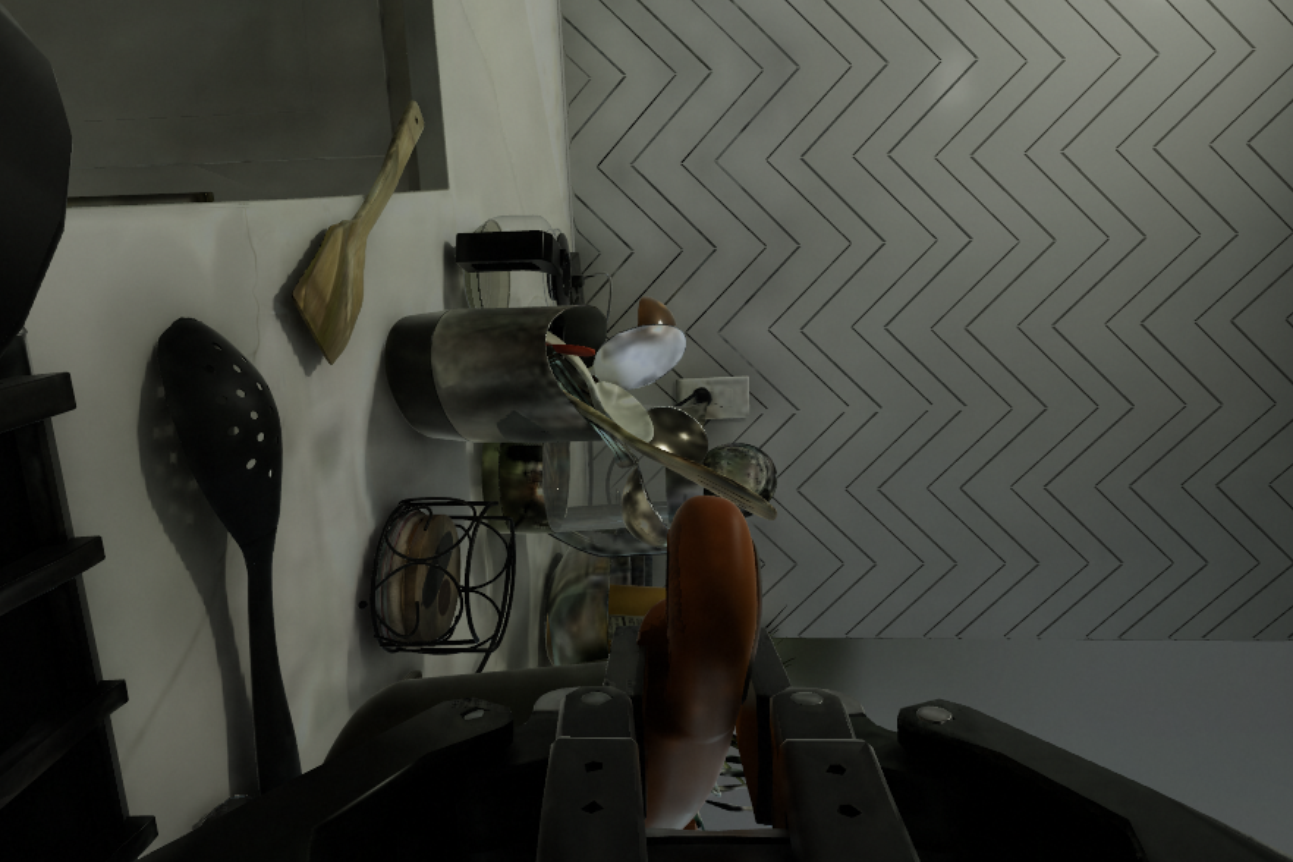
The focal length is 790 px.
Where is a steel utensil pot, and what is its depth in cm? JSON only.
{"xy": [463, 364], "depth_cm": 59.8}
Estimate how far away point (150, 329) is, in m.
0.37
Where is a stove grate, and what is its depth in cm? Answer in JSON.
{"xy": [66, 597], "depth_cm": 29.1}
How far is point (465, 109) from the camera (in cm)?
83.6
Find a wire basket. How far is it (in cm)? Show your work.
Pixel: (383, 537)
Edge pixels: (440, 655), (445, 497)
Apparent size = sqrt((445 - 440)**2 + (655 - 497)**2) = 158 px
Actual size ~ 11.8 cm
Depth = focal length * actual size / apparent size = 790 * 11.8 / 158 = 59.0 cm
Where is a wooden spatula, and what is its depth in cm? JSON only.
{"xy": [340, 299], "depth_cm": 52.3}
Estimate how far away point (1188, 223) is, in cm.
133.3
